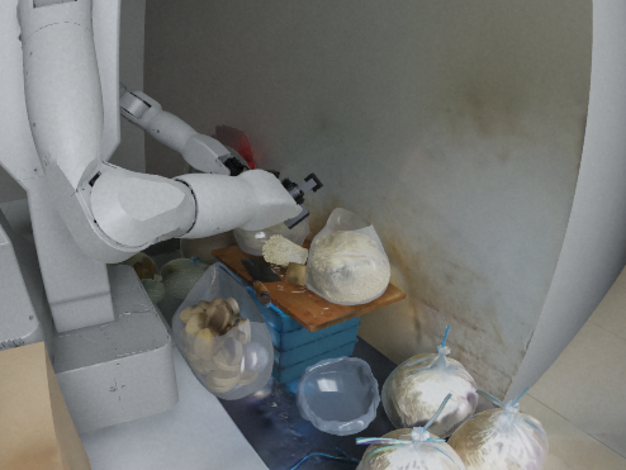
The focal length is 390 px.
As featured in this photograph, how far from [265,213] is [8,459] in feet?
1.930

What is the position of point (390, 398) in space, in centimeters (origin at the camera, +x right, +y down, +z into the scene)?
(20.1, 40.2, 88.8)

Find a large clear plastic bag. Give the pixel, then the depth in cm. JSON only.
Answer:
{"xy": [352, 267], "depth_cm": 92.2}

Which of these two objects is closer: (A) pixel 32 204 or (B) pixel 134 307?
(A) pixel 32 204

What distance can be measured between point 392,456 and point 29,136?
3.065ft

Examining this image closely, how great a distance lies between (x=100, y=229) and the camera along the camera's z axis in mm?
408

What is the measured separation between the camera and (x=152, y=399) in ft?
2.551

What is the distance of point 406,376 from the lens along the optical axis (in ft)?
2.877

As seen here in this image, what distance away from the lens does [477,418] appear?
2.484ft

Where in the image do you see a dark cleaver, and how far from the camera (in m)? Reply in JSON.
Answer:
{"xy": [264, 274], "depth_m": 1.113}

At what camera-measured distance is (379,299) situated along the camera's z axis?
1029 mm

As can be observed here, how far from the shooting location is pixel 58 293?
2.378 ft

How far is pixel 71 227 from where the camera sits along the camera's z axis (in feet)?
1.368

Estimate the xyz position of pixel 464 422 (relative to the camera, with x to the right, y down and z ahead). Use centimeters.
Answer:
(36.6, 42.9, 78.4)

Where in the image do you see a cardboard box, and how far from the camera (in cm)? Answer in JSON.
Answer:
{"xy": [24, 389], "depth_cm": 44.8}

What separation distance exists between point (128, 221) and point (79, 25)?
12.13 inches

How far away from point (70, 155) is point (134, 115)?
2.841 ft

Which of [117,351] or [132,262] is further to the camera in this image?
[132,262]

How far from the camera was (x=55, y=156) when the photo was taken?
0.385m

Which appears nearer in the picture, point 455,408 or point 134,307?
point 455,408
